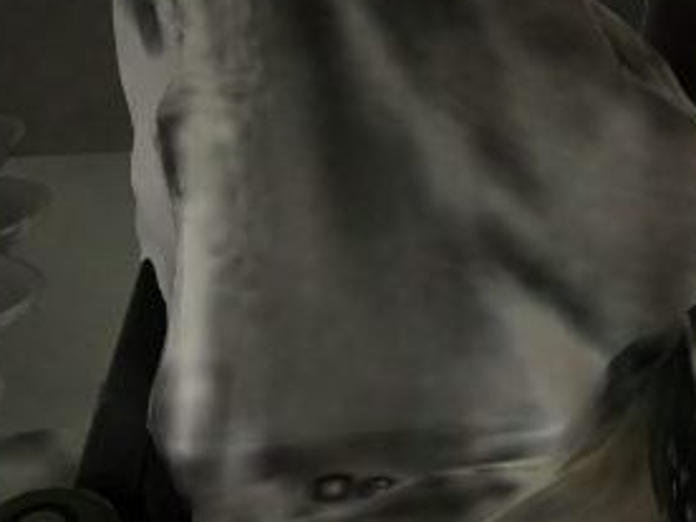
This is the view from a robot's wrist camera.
From the viewpoint of this photo, the spot at pixel (364, 56) is 11.8 cm away.
The spot at pixel (417, 319) lies at a distance from the spot at pixel (631, 319) of about 2.3 cm.
The spot at pixel (344, 134) has a depth from the camera of 11.5 cm.
The camera is separated from the spot at pixel (684, 3) by 26.6 cm.
The camera sees the spot at pixel (220, 371) at a depth of 10.9 cm.
Looking through the camera, the spot at pixel (417, 319) is about 11.3 cm away.
